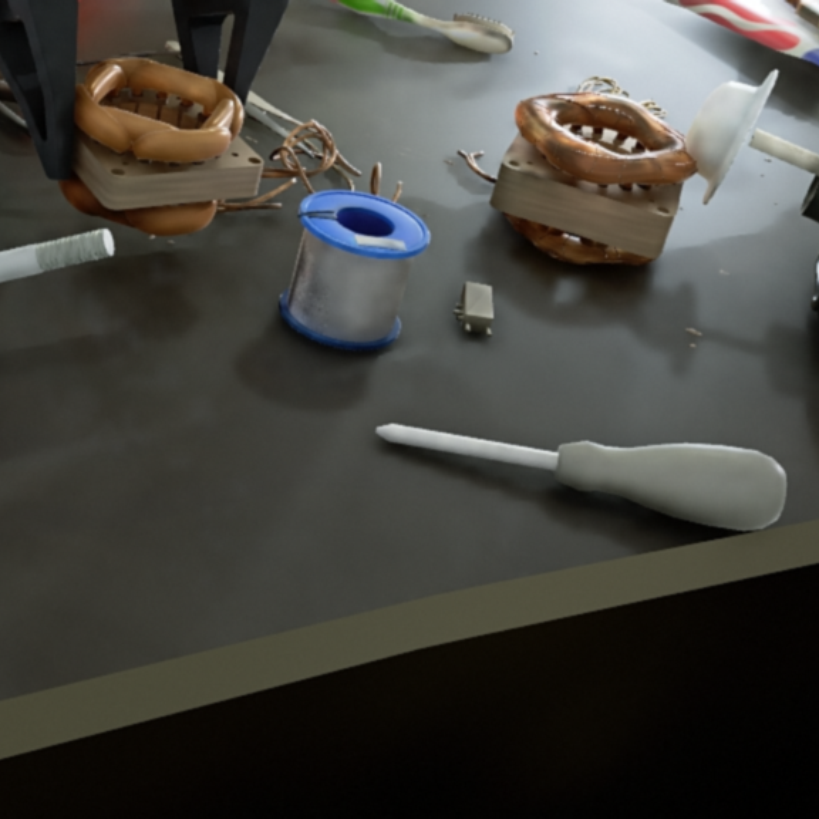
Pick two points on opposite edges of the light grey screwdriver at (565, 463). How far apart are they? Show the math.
Real size ≈ 13.2 cm
Endpoints: (385, 438), (785, 495)
Size in the image = √((785 - 385)² + (495 - 438)²) = 404 px
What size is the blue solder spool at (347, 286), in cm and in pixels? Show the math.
Real size ≈ 6.2 cm
Endpoints: (333, 346), (371, 194)
Size in the image = √((371 - 333)² + (346 - 194)²) = 157 px
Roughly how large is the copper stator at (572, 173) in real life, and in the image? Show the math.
Real size ≈ 7.6 cm
Endpoints: (504, 154), (679, 203)
Size in the image = √((679 - 504)² + (203 - 154)²) = 182 px
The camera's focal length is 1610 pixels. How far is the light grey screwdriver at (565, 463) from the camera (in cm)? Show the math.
Distance = focal length × real size / size in the image = 1610 × 13.2 / 404 = 52.6 cm
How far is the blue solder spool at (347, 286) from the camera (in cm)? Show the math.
Distance = focal length × real size / size in the image = 1610 × 6.2 / 157 = 63.6 cm
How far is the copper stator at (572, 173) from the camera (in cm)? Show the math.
Distance = focal length × real size / size in the image = 1610 × 7.6 / 182 = 67.2 cm
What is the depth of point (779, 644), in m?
0.648
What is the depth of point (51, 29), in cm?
56.6
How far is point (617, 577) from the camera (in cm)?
52.5
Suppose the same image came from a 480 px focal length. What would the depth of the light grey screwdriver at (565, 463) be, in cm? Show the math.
Distance = focal length × real size / size in the image = 480 × 13.2 / 404 = 15.7 cm
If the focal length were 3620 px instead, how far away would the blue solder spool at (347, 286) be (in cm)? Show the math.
Distance = focal length × real size / size in the image = 3620 × 6.2 / 157 = 143.0 cm
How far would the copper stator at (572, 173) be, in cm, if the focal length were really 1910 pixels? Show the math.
Distance = focal length × real size / size in the image = 1910 × 7.6 / 182 = 79.8 cm
